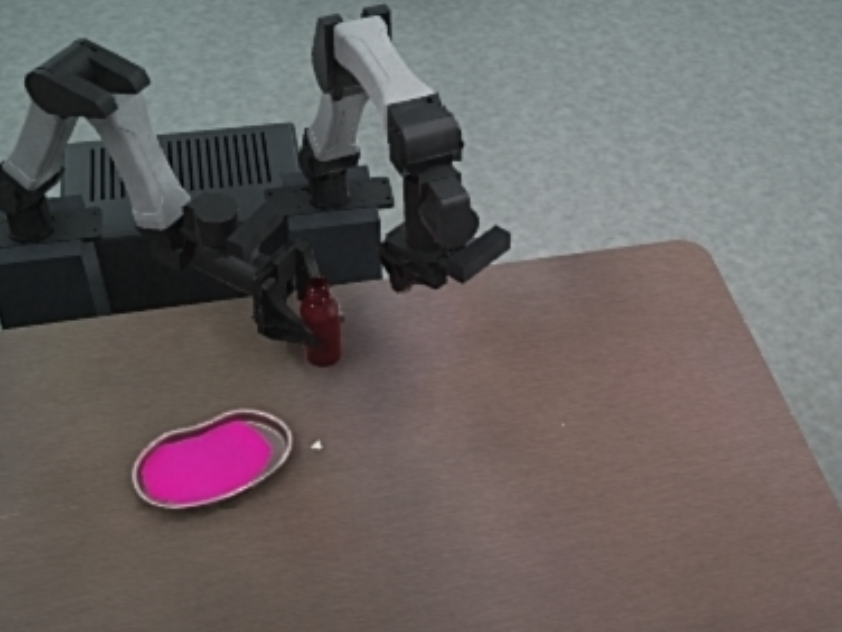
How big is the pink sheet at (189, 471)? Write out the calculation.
Real size ≈ 15.7 cm
Edges: (145, 486), (268, 445)
Apparent size = sqrt((268 - 145)^2 + (486 - 445)^2) = 130 px
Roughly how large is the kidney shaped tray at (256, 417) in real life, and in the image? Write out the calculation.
Real size ≈ 20.1 cm
Edges: (134, 487), (290, 435)
Apparent size = sqrt((290 - 134)^2 + (487 - 435)^2) = 164 px
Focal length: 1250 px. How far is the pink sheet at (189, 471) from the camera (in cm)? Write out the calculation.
Distance = focal length * real size / apparent size = 1250 * 15.7 / 130 = 151.0 cm
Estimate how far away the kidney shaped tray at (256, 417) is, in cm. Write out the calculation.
Distance = focal length * real size / apparent size = 1250 * 20.1 / 164 = 153.2 cm
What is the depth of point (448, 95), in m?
3.44
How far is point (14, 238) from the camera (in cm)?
185.6
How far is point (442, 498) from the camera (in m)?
1.58
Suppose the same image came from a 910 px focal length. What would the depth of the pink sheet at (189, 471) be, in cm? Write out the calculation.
Distance = focal length * real size / apparent size = 910 * 15.7 / 130 = 109.9 cm
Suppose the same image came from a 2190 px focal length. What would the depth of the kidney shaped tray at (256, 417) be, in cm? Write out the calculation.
Distance = focal length * real size / apparent size = 2190 * 20.1 / 164 = 268.4 cm
